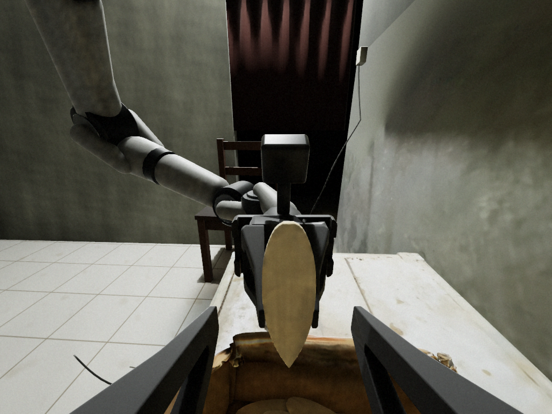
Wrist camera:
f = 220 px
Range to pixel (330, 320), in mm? About 432 millimeters.
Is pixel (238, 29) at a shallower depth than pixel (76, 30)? No.
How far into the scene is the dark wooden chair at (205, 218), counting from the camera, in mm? About 1319 millimeters.
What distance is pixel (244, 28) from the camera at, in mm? About 1443 millimeters.
